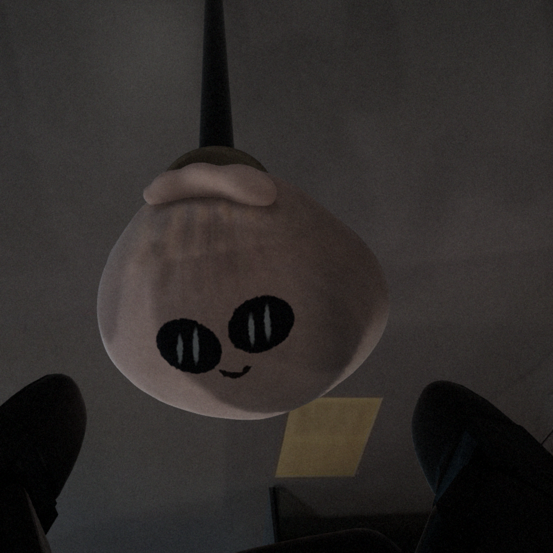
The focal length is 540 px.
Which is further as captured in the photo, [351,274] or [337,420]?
[337,420]

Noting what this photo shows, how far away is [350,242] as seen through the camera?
0.537ft

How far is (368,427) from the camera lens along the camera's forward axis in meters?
1.851

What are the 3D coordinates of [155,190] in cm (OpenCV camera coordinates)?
(-3.4, -2.4, 15.3)

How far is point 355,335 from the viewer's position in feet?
0.522

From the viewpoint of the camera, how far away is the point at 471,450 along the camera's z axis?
4.78 inches

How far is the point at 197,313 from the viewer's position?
0.476 feet

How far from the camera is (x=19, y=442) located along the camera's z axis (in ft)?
0.391

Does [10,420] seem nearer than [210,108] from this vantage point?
Yes

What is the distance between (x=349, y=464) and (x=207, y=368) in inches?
77.34

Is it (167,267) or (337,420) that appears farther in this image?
(337,420)

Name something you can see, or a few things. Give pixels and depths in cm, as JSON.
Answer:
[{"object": "toy dumpling", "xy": [247, 334], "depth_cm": 14.6}]

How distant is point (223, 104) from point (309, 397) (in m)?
0.166

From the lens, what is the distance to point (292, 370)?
0.502 feet

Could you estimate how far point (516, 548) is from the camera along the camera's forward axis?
0.268 feet

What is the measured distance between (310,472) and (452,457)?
198.5 cm

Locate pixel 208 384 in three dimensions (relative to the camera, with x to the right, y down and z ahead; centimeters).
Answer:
(-1.9, 3.0, 15.3)
